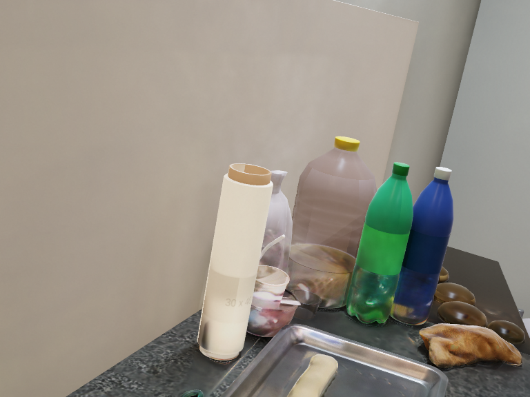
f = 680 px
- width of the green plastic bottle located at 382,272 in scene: 0.09 m
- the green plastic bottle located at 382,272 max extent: 0.30 m
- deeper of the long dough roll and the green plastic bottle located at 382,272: The green plastic bottle
